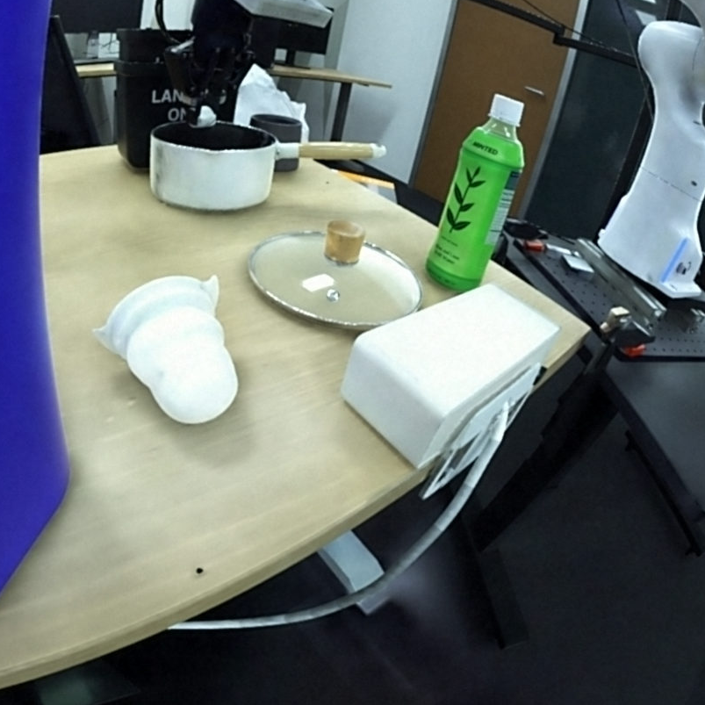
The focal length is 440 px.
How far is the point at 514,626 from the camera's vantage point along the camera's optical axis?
2.676ft

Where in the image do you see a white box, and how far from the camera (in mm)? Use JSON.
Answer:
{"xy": [406, 387], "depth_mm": 250}

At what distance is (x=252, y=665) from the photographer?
71.9 centimetres

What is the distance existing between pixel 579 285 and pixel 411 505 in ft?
2.421

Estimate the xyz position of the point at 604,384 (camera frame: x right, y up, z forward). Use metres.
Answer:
(0.298, -0.042, 0.467)

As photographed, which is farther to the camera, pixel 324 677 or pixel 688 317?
pixel 324 677

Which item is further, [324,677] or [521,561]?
[521,561]

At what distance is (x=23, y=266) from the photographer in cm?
11.4

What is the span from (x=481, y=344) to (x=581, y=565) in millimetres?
1142

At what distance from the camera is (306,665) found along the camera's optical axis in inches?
29.42

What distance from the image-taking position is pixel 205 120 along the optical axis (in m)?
0.468

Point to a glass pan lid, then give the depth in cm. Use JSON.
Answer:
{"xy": [312, 284], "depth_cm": 37.1}

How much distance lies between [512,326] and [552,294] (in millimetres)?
322

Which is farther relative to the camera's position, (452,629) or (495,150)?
(452,629)

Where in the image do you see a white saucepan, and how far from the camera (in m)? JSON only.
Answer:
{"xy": [205, 165], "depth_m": 0.444}

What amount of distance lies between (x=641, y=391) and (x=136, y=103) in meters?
0.738

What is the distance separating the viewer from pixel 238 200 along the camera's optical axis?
19.32 inches

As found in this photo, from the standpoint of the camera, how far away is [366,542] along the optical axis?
101.2cm

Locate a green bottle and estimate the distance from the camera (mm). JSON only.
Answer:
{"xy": [475, 234], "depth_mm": 419}

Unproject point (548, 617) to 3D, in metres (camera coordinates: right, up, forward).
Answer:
(0.516, -0.675, 0.925)

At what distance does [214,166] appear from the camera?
447 millimetres
